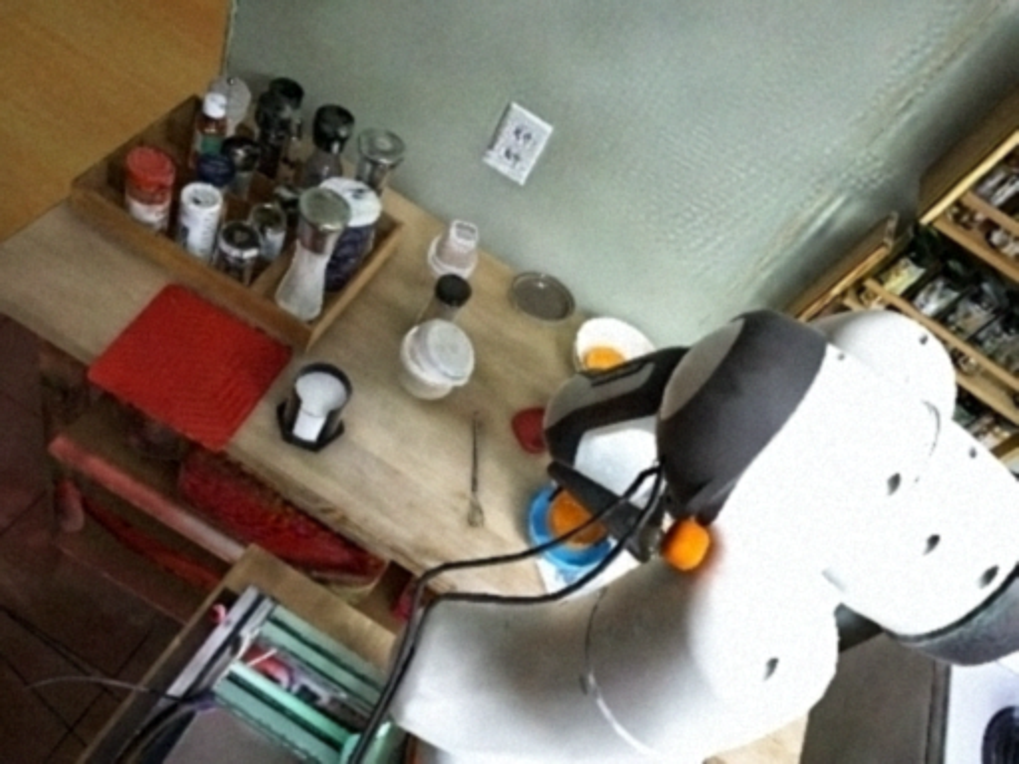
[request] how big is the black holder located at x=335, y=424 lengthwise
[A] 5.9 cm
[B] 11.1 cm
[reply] [B]
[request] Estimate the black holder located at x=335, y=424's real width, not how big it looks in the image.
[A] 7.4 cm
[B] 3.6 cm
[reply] [A]
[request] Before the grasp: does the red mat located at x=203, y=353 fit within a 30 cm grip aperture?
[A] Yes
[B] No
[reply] [A]
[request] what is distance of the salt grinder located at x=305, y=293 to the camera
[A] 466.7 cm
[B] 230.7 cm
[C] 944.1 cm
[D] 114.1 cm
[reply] [D]
